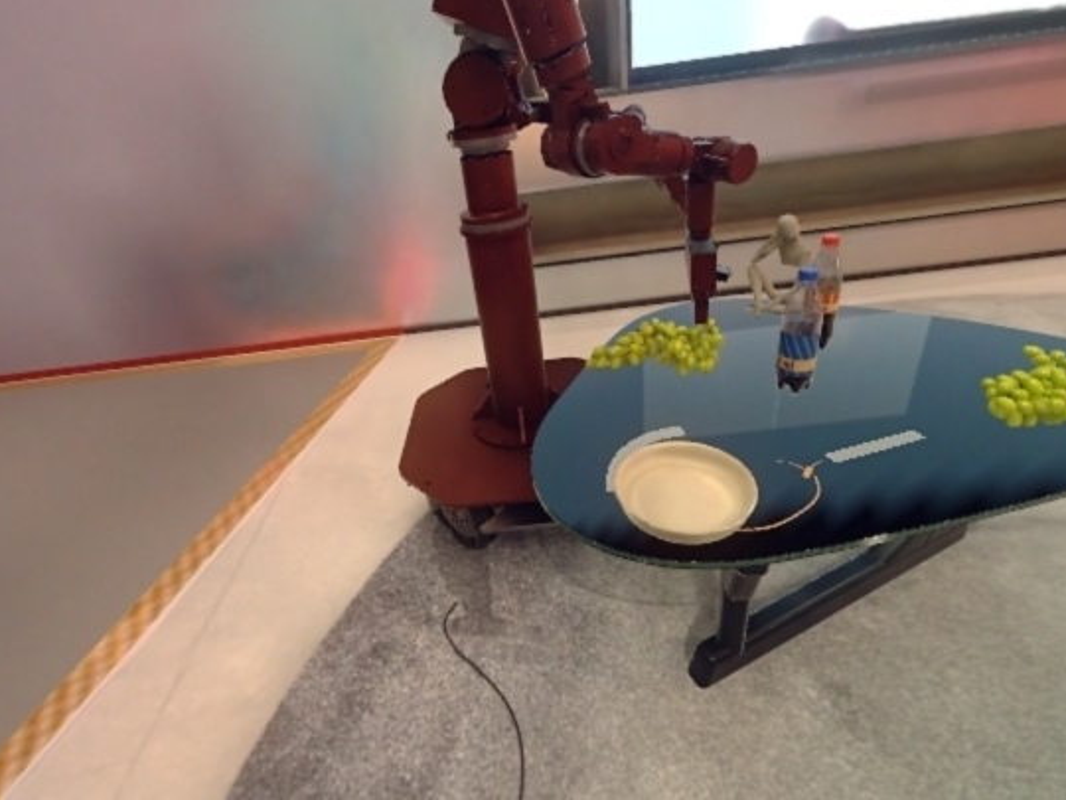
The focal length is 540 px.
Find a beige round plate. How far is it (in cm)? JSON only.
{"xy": [662, 479], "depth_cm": 83.9}
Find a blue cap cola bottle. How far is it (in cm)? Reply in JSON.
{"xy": [810, 320], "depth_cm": 92.0}
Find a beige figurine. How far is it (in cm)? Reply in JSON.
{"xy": [788, 234], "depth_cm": 120.8}
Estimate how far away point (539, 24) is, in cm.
57.8
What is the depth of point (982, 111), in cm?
202.5
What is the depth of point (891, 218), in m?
2.245
